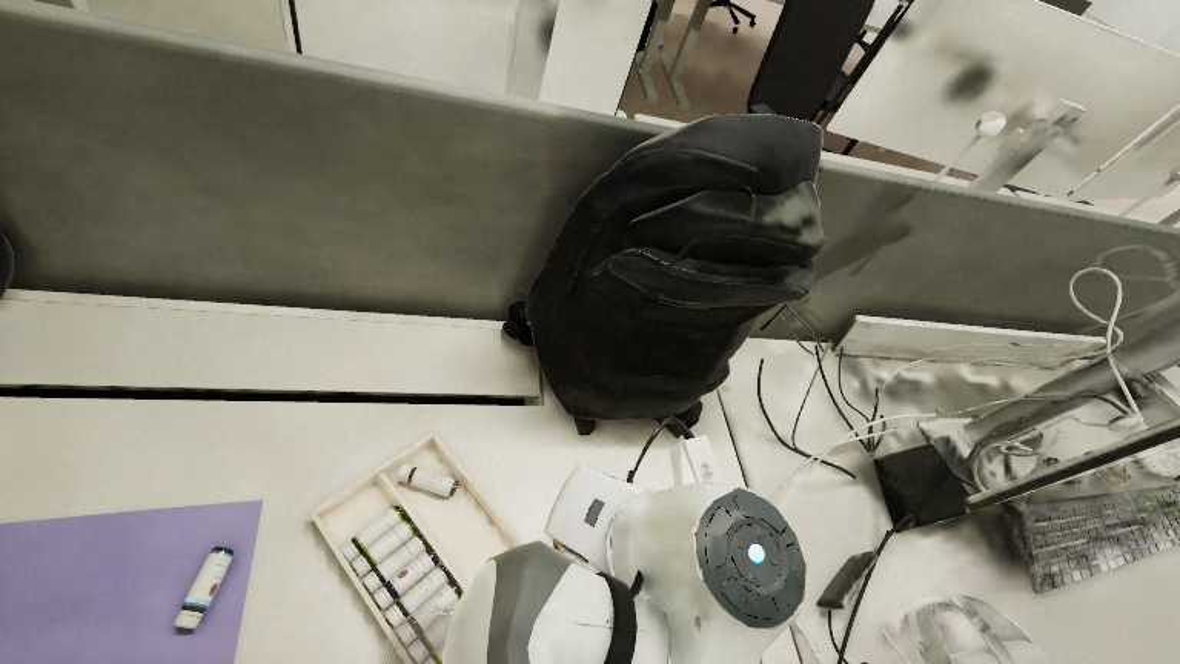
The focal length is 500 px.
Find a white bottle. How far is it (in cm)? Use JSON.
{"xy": [409, 578], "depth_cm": 60.5}
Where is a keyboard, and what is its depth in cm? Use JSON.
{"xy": [1123, 529], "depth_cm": 100.4}
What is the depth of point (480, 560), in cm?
66.0
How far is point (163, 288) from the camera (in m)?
0.76
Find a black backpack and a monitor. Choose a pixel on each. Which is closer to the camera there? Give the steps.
Black backpack: at (652, 275), depth ~ 59.3 cm
Monitor: at (1016, 481), depth ~ 76.0 cm
Compare the depths: 59.3 < 76.0
Closer: black backpack
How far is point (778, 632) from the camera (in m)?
0.27
